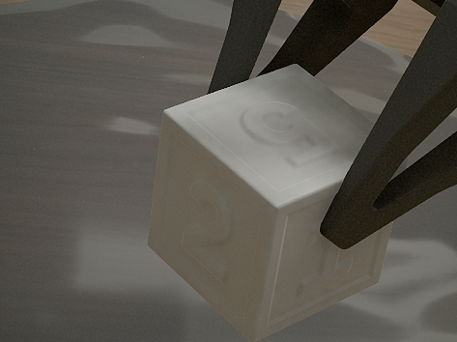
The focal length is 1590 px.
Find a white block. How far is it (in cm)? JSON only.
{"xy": [214, 154], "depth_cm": 43.7}
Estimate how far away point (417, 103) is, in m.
0.422
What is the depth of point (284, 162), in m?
0.439
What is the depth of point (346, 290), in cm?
47.1
